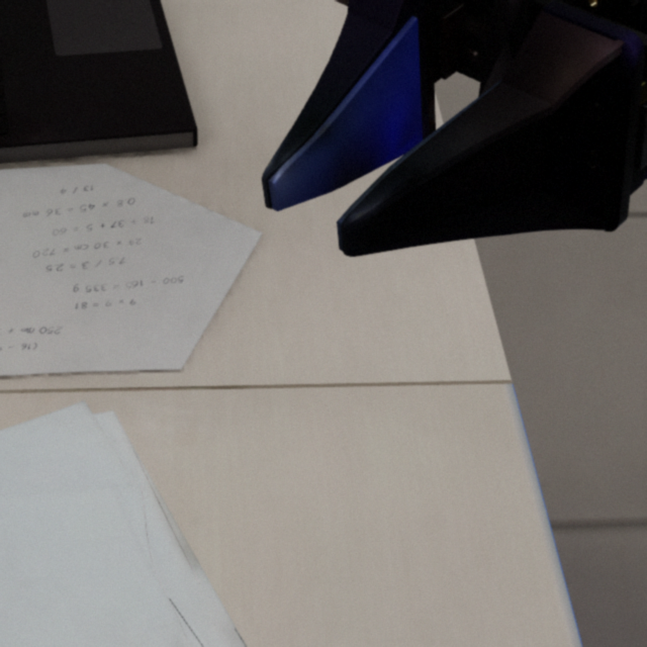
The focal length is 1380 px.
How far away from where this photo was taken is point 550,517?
1.63 meters

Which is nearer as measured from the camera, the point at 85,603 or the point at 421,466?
the point at 85,603

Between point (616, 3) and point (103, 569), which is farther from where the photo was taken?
point (103, 569)

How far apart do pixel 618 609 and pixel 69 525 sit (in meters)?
1.03

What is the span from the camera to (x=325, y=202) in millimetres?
823

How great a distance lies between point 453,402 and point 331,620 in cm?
15.0

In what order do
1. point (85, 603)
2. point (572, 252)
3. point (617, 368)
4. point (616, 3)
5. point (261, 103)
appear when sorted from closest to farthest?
1. point (616, 3)
2. point (85, 603)
3. point (261, 103)
4. point (617, 368)
5. point (572, 252)

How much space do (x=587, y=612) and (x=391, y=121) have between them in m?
1.25

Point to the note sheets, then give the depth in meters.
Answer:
(64,241), 0.779 meters

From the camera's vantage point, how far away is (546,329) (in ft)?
6.16

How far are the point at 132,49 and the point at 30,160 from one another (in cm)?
12.3

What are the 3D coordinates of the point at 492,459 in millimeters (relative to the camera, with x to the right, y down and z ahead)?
(83, 67, 676)

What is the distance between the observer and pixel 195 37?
0.95 meters

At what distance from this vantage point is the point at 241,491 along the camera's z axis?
2.137 ft

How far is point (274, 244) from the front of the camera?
79.1cm

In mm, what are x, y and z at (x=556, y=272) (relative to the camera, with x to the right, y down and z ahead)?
(332, -73, 1969)

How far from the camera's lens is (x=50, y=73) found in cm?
88.3

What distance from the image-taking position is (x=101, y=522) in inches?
24.91
